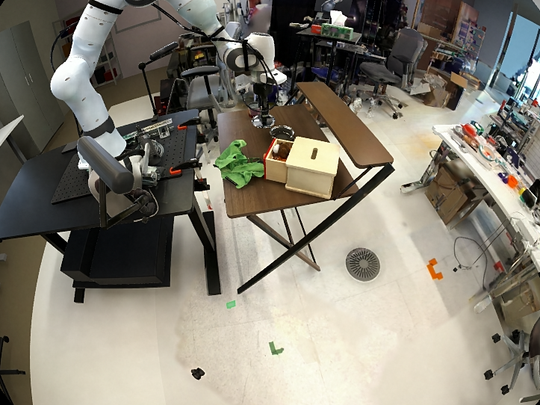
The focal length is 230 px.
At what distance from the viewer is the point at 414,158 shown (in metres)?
1.92

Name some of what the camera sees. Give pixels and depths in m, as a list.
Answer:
- wooden box (300, 169): 0.671 m
- green towel (237, 171): 0.785 m

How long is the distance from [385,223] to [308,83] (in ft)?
3.53

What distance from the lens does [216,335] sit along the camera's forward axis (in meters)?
1.07

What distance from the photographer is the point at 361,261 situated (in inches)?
51.78

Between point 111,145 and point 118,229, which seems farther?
point 118,229

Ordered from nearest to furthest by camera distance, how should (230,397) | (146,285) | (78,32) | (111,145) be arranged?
(78,32), (111,145), (230,397), (146,285)

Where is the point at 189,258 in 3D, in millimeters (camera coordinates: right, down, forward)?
(-504, 353, 1351)

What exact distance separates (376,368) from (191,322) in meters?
1.04

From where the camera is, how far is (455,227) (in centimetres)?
142.0

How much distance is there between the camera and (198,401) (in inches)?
32.66

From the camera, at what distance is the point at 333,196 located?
72.6 cm

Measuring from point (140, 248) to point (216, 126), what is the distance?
123.0 centimetres

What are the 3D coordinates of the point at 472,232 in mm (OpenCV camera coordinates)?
(1678, 258, 1380)

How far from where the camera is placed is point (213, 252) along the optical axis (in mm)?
1346

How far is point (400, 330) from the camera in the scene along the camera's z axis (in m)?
1.03

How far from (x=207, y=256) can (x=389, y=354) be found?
1.21 metres

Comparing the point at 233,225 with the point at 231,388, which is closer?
the point at 231,388
